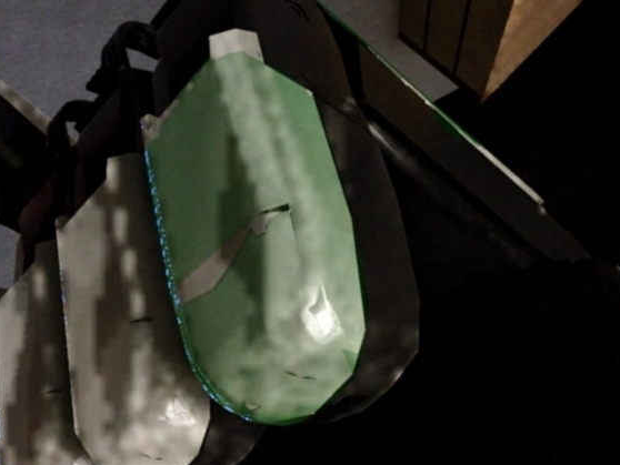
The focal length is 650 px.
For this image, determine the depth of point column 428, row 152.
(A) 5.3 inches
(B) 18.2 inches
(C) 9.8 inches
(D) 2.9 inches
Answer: (D)
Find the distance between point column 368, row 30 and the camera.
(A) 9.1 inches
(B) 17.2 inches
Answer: (B)
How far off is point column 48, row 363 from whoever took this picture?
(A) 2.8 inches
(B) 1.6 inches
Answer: (A)
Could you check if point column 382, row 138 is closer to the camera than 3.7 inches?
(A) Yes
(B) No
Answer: (A)
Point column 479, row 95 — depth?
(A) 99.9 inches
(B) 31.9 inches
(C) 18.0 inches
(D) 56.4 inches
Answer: (C)
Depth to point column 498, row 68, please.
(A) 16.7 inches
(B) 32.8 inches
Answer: (A)
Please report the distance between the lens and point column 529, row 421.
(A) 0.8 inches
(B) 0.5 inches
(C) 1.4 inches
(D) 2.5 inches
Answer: (D)
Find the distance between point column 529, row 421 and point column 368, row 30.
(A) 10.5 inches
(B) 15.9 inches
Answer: (B)
